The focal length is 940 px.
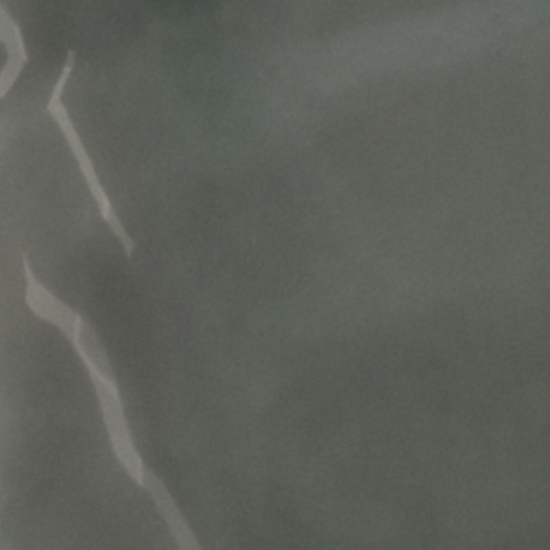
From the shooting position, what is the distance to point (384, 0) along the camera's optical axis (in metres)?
0.087

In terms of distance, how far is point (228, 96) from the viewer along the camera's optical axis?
0.078 meters

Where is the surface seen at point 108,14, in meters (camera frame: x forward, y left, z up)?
(0.073, 0.013, 0.020)

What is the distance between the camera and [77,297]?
0.225 ft

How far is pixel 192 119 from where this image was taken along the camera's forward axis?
0.075 meters

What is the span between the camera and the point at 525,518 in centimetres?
8.1

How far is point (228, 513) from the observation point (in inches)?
2.76

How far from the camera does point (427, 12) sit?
0.088 metres

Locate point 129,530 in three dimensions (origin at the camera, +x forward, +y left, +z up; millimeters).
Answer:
(69, 11, -19)

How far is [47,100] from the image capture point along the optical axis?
7.1 cm

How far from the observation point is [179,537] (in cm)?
6.9
